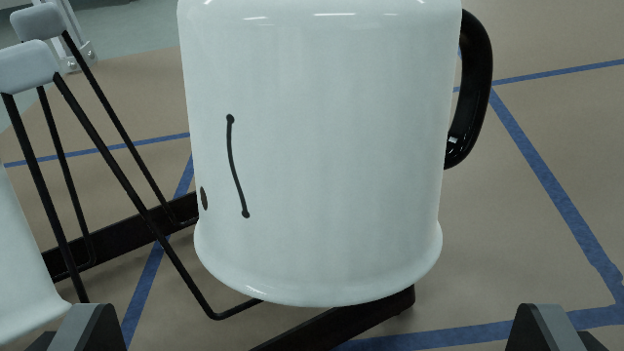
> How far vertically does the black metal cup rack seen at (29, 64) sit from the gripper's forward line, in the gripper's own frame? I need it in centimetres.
Move 3.0 centimetres up.
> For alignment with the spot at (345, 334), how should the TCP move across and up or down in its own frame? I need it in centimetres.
Go 1.4 centimetres right and 9.1 centimetres down.
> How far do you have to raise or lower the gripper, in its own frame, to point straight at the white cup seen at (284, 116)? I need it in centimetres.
Go 3.4 centimetres up.
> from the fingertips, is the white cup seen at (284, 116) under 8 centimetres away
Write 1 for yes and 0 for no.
1
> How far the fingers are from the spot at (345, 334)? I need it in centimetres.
roughly 11.6 centimetres
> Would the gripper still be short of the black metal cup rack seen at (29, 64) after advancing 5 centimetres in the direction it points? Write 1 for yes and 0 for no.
1
